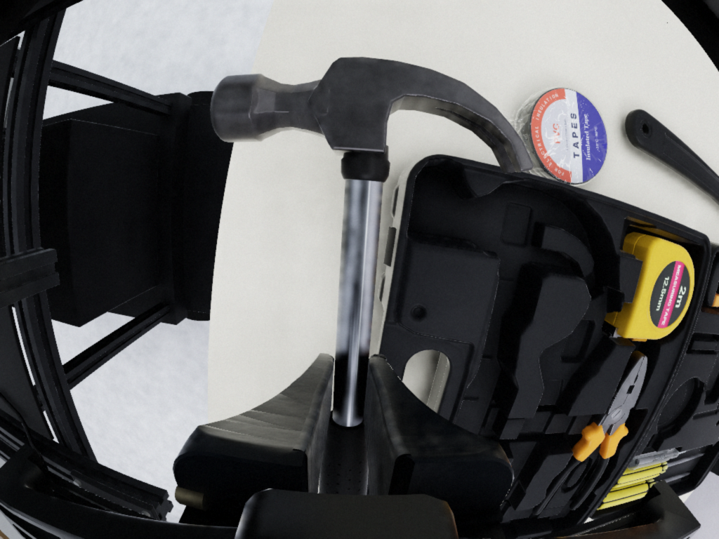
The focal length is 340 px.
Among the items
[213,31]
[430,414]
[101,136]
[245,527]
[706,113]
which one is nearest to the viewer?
[245,527]

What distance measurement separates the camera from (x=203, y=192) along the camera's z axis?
71.0 cm

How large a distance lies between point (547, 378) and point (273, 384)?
16.5cm

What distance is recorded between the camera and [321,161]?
0.531 ft

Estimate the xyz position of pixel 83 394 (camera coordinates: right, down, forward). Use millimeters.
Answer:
(-1272, 574, 1106)

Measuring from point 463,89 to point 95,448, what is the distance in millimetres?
2042

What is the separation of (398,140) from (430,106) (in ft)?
0.22

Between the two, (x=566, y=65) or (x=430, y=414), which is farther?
(x=566, y=65)

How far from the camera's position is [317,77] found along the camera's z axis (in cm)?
15.1

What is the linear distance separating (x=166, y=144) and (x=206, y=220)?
203 millimetres

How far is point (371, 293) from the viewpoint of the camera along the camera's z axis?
0.10 meters

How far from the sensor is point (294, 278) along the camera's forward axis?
0.578 feet

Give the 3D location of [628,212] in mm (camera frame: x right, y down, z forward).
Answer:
(141, -30, 135)

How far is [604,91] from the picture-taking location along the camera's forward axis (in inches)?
5.73

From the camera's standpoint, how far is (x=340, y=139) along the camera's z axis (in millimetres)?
88

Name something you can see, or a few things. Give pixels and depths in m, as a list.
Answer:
- adjustable wrench (646, 131): 0.140 m

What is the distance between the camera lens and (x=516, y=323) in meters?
0.16

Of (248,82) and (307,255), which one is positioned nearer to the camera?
(248,82)
